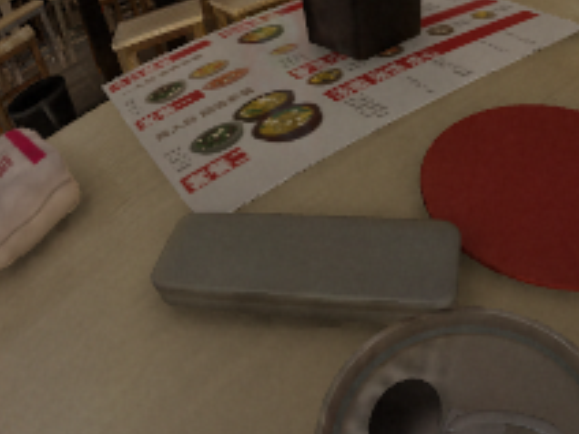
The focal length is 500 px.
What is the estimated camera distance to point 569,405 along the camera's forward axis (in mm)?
78

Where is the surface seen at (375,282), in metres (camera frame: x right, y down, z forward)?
(0.040, 0.031, 0.229)

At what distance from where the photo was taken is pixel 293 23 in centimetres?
53.1

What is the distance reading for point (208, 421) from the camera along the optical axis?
0.719 ft

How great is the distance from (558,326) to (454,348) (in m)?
0.152

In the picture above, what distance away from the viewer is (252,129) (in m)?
0.382

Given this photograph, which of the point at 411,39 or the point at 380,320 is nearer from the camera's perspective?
the point at 380,320

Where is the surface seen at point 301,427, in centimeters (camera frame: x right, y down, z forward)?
(0.2, 9.1, 20.7)

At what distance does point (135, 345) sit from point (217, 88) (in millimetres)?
260

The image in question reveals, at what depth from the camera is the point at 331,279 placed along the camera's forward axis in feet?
0.774

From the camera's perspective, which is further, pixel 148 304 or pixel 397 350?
pixel 148 304

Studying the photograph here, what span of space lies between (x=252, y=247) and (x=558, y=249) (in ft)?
0.534

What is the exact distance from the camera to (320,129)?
0.363 metres

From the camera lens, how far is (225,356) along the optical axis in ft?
0.798

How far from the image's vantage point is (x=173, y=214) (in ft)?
1.089

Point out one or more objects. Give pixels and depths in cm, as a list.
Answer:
- paper menu mat (236, 143): 37.3 cm
- grey long case (222, 274): 25.4 cm

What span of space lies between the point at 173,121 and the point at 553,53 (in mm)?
346

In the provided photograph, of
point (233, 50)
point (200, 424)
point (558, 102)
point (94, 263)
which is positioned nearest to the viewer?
point (200, 424)
